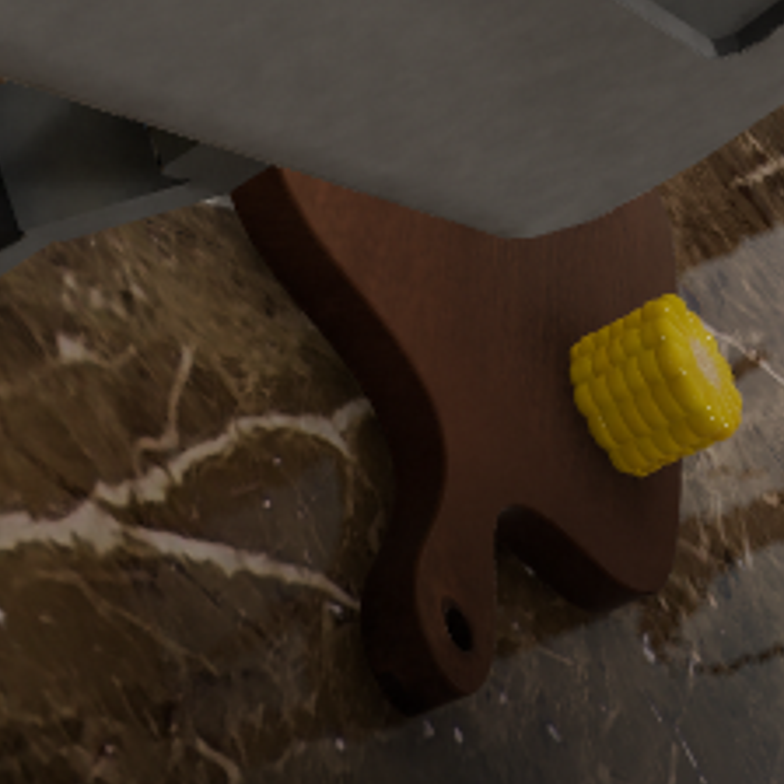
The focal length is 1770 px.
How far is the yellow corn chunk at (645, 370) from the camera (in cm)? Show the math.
Physical span ~ 4.4 cm
Opposite edges: (619, 318), (687, 454)
Apparent span = sqrt((687 - 619)**2 + (454 - 318)**2) = 152 px
Distance from the camera = focal length * physical span / apparent span = 1770 * 4.4 / 152 = 51.2 cm
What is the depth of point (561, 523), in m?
0.48
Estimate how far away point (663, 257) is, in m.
0.65
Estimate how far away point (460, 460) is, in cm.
44.6
